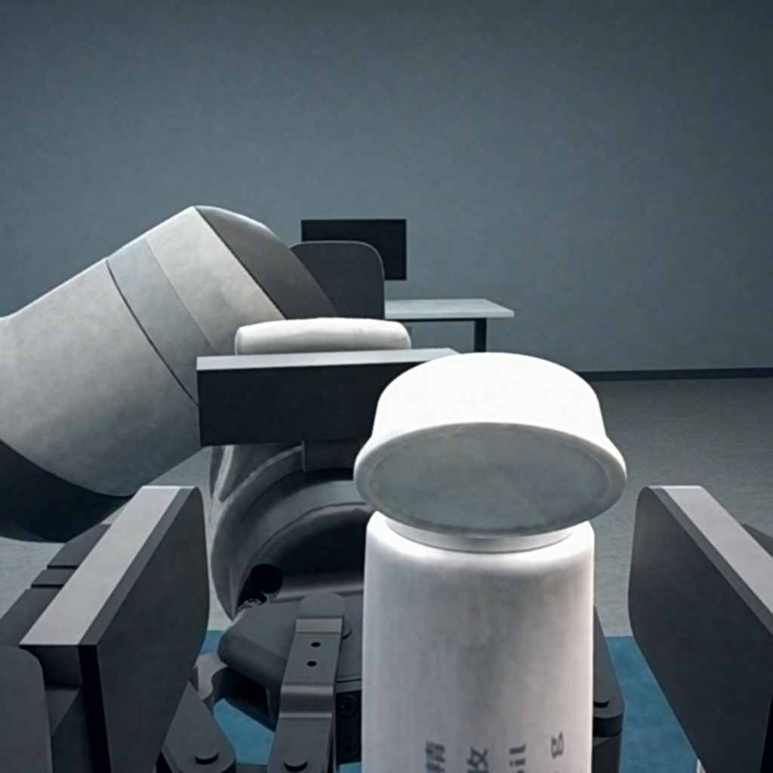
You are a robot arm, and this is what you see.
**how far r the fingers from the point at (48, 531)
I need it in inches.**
10.7 inches

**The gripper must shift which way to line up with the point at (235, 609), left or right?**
left

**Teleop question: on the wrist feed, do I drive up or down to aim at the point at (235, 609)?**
down

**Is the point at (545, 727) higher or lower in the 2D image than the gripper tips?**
lower

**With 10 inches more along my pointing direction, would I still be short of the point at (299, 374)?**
no

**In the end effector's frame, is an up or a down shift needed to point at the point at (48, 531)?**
down

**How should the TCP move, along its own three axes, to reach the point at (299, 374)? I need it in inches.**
left: 1.3 inches; down: 0.6 inches; forward: 6.0 inches

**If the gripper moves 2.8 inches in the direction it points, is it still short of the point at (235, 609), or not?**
yes

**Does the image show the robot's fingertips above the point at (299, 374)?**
no

